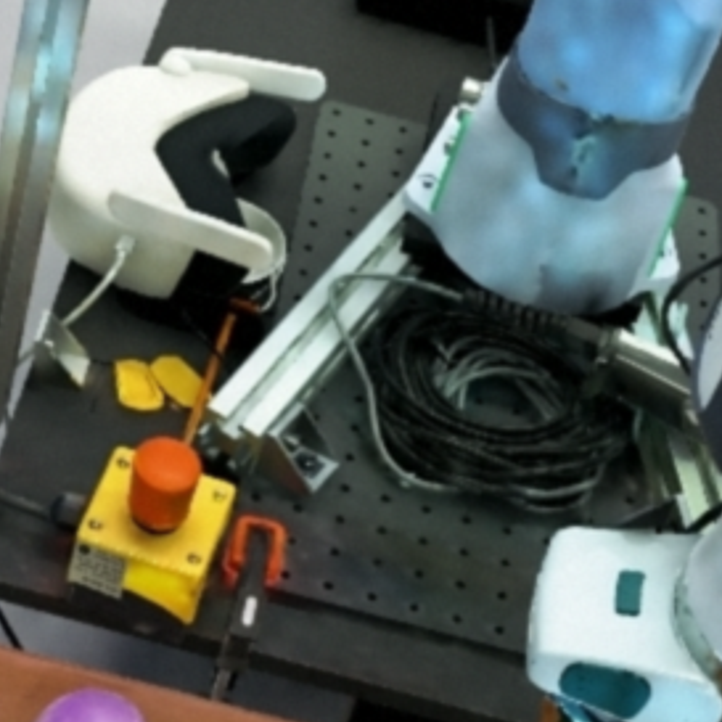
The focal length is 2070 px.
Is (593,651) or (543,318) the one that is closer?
(593,651)

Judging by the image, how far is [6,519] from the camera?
1.188 m

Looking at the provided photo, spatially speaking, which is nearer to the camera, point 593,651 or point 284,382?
point 593,651

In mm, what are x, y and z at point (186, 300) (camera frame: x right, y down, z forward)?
(-113, -39, 1341)

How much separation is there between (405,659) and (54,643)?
0.887 metres

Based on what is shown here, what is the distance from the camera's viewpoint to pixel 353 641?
119.1cm

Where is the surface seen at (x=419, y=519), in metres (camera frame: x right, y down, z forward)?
(0.034, 0.094, 1.251)

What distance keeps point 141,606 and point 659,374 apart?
35.3 centimetres

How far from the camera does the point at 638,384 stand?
127.8cm

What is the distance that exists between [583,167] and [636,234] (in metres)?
0.081

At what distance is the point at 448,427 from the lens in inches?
49.57

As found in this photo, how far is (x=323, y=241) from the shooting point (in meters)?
1.404

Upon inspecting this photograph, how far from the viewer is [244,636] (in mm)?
1118

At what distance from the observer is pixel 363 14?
1.627 metres

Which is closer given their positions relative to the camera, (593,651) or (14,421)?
(593,651)

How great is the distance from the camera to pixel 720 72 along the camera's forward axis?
1.692 metres

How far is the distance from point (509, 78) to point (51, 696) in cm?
47.4
